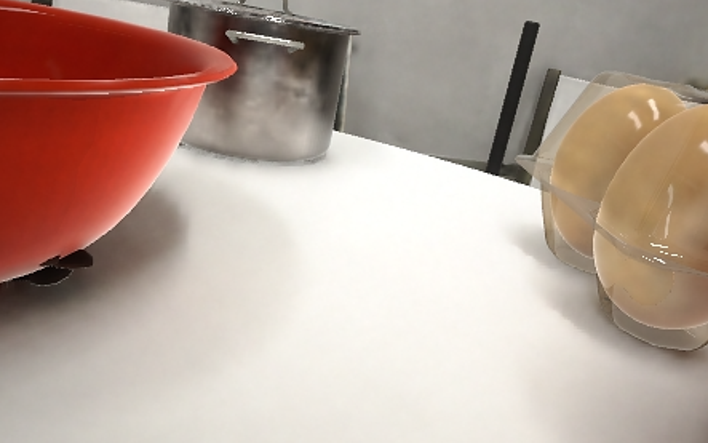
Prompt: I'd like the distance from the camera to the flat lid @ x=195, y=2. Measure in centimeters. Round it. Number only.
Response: 24

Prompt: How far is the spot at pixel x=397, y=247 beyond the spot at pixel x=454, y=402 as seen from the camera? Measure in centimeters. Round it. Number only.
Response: 8

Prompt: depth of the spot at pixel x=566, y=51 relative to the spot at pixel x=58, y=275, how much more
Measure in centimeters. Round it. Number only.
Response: 96

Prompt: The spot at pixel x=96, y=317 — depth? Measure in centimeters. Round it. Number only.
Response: 13

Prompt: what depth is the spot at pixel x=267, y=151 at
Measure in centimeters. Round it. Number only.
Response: 27

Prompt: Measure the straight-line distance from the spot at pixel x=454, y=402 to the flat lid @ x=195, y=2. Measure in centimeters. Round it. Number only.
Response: 20

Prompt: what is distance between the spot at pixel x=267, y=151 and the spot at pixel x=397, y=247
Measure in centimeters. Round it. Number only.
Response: 9

